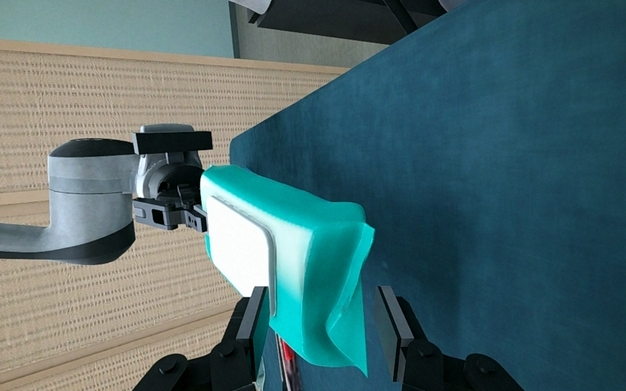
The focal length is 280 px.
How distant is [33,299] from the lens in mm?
926

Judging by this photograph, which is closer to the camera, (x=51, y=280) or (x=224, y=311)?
(x=51, y=280)

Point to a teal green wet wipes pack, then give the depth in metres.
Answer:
(283, 253), 0.162 metres

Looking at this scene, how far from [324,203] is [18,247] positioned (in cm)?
43.2

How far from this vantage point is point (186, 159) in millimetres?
398

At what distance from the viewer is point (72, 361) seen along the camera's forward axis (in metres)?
0.962

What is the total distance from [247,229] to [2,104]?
1175 mm

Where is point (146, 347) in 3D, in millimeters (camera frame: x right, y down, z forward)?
(-630, 574, 1070)

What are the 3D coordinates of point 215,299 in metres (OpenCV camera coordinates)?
(-0.403, 0.428, 1.170)

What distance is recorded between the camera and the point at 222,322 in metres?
1.190

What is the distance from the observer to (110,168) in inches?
15.21

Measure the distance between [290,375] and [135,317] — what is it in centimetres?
87.3

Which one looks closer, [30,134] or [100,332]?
[30,134]

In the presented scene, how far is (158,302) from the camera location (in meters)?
1.080

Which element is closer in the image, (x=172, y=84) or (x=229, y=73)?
(x=172, y=84)

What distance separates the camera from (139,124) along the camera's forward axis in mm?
1021

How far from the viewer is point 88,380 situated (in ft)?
3.280
